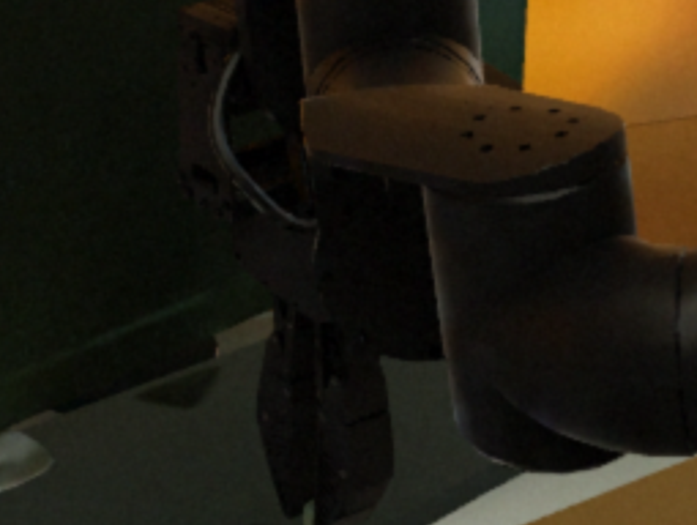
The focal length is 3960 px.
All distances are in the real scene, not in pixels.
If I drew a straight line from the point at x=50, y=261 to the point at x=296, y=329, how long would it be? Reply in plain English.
Straight-line distance, the point at x=50, y=261 to the point at x=296, y=329: 0.21 m.
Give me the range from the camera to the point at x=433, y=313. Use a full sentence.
The point at x=433, y=313 appears at a camera distance of 1.54 m.
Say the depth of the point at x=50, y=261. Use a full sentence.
The point at x=50, y=261 is at a depth of 2.02 m.
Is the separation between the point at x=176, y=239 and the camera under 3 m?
yes
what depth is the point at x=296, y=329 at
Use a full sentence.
The image puts the point at x=296, y=329 at a depth of 1.86 m.
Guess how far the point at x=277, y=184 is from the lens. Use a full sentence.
The point at x=277, y=184 is at a depth of 1.79 m.
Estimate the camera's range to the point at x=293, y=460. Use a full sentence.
Seen from the camera, the point at x=293, y=460 lies at a depth of 1.90 m.
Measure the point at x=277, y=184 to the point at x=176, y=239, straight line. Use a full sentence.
The distance of the point at x=277, y=184 from the point at x=176, y=239 is about 0.30 m.
